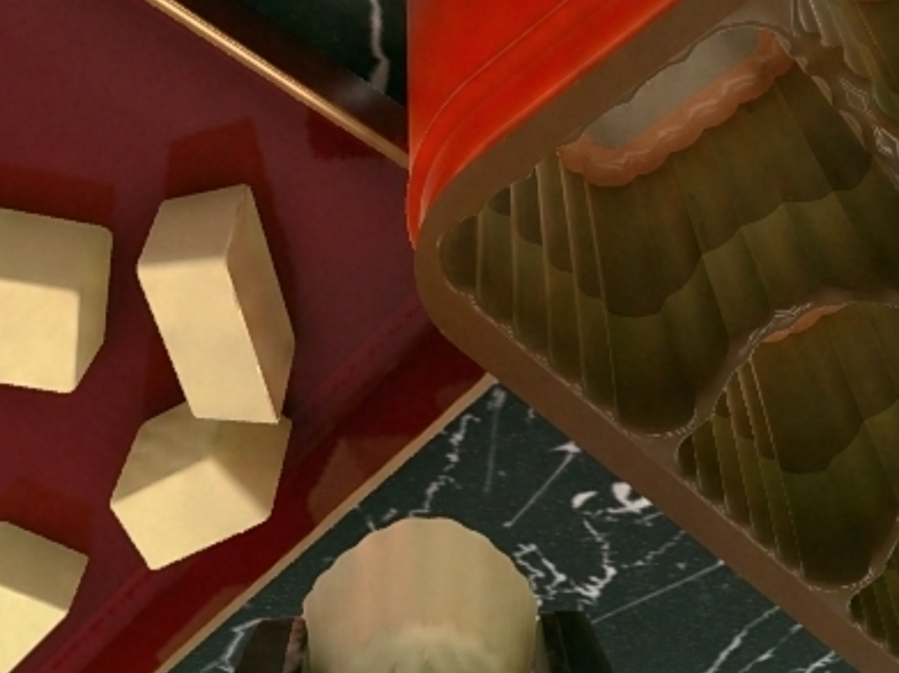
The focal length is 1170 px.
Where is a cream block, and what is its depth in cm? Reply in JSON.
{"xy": [10, 318], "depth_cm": 18.6}
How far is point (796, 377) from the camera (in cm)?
18.9
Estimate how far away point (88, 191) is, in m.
0.19
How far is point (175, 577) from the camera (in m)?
0.26
